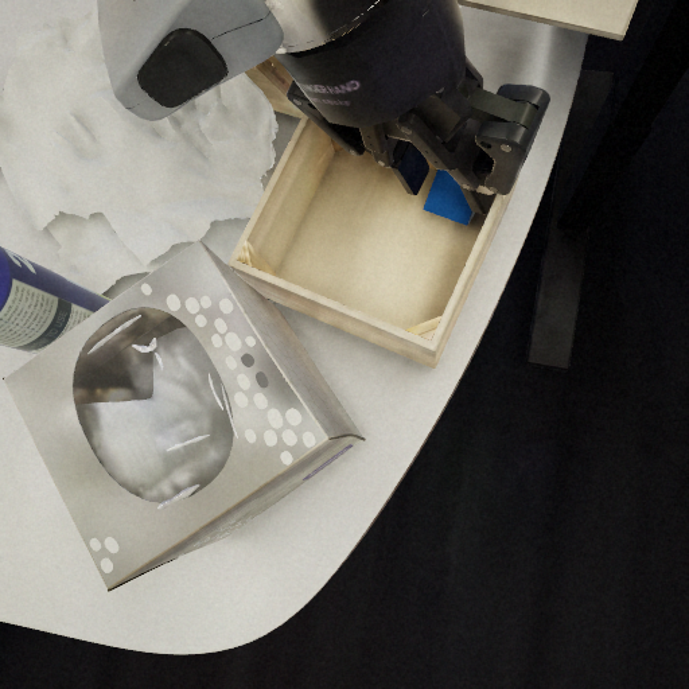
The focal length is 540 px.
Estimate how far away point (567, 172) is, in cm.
104.8
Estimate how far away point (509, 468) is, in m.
1.037
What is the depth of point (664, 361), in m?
1.031
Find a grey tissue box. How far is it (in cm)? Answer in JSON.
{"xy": [135, 429], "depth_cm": 23.5}
